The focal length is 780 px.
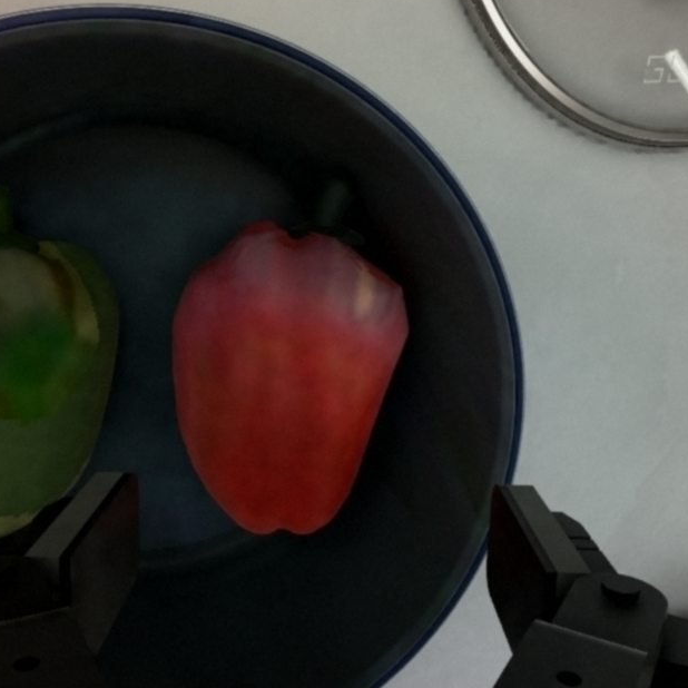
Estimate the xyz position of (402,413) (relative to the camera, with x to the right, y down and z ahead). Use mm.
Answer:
(18, 21, 239)

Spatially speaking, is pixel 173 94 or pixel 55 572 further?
pixel 173 94

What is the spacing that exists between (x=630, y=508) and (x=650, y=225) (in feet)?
0.362

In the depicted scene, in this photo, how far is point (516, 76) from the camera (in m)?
0.251

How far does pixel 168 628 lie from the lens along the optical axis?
0.231 meters

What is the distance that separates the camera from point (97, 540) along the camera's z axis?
0.403 ft

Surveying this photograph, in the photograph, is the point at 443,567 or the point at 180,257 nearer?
the point at 443,567

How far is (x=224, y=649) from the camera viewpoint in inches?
8.67

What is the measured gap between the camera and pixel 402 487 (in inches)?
8.96

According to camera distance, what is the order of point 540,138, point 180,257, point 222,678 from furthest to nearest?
point 540,138, point 180,257, point 222,678

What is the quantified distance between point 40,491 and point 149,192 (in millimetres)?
90

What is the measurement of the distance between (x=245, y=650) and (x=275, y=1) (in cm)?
18.9

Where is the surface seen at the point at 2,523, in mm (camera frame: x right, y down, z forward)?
(-86, 45, 196)

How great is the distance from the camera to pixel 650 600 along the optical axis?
0.103 meters

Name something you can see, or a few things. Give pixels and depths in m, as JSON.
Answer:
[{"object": "red bell pepper", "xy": [293, 367], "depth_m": 0.190}]

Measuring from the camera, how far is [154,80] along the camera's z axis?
19.1 centimetres

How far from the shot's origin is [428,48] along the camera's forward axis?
247 millimetres

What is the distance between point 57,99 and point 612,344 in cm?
20.4
